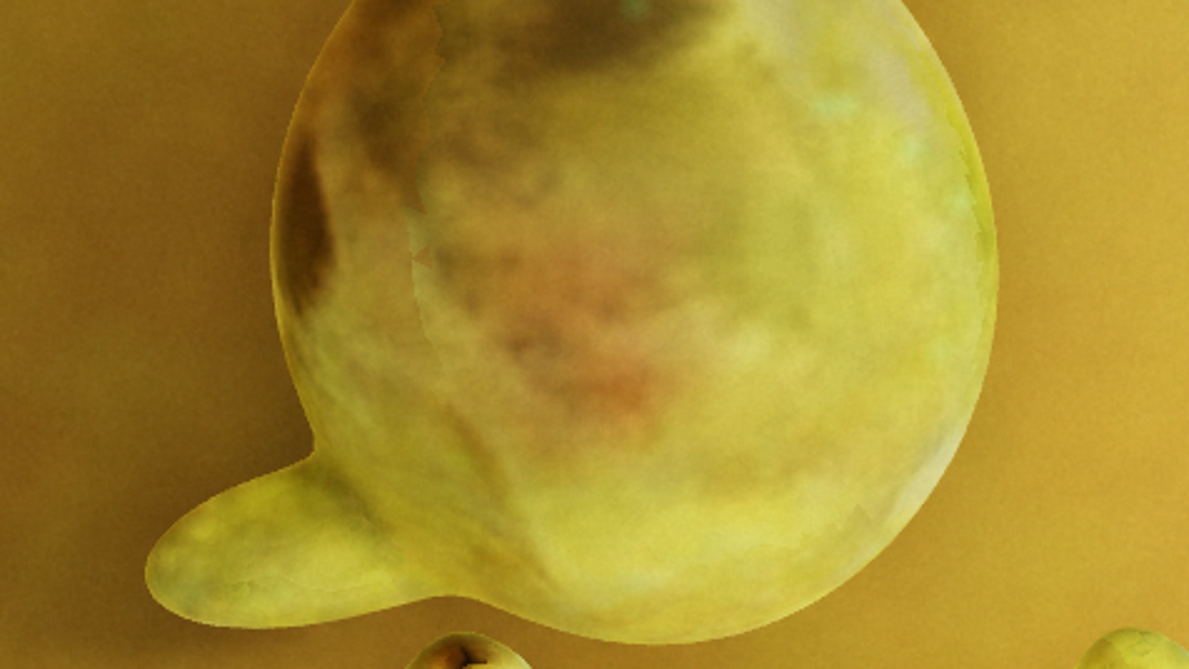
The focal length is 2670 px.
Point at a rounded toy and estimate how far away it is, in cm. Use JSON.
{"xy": [563, 111], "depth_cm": 14.0}
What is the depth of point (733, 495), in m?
0.14
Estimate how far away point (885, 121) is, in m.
0.14
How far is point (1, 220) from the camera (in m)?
0.21
